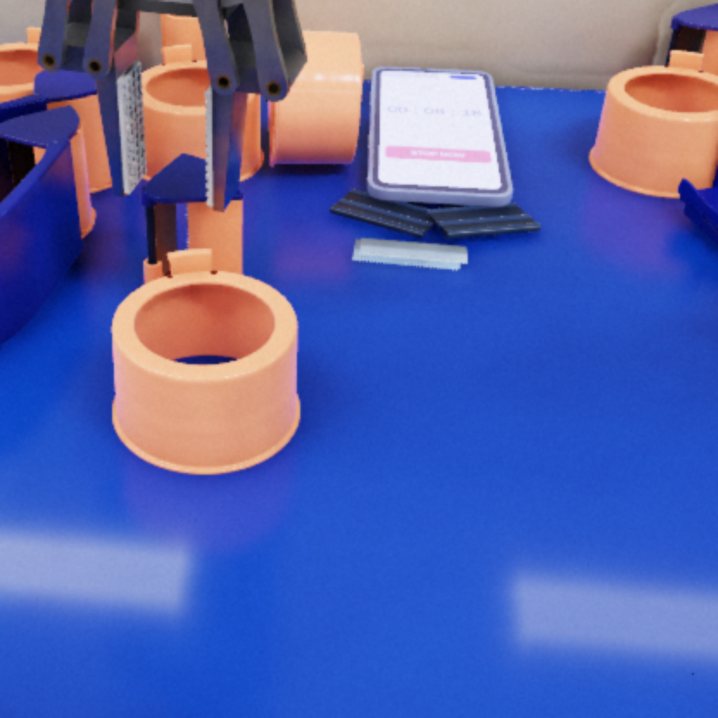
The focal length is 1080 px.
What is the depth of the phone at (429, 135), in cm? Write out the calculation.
True size ≈ 8.0 cm
Edge pixels: (369, 133), (503, 139)
Apparent size = √((503 − 369)² + (139 − 133)²) = 134 px
Distance from the camera = focal length × true size / apparent size = 1080 × 8.0 / 134 = 64.5 cm
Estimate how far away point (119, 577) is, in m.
0.391
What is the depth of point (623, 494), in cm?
42.4
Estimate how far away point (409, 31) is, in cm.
73.2
